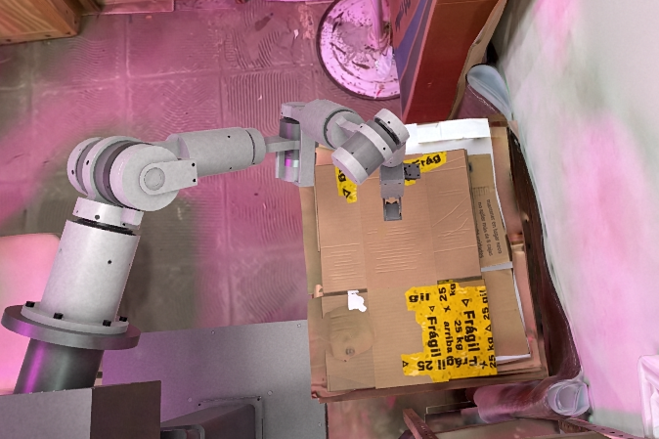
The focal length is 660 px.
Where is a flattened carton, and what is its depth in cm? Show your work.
Position in the image: (346, 335)
Edges: (309, 348), (372, 344)
Size in the image = sqrt((372 - 309)^2 + (348 - 344)^2) = 63 px
Real size: about 14.1 cm
Distance from the camera = focal length * real size / size in the image = 660 * 14.1 / 63 = 147.7 cm
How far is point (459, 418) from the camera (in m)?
1.93
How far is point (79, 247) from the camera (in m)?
0.84
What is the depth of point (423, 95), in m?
2.16
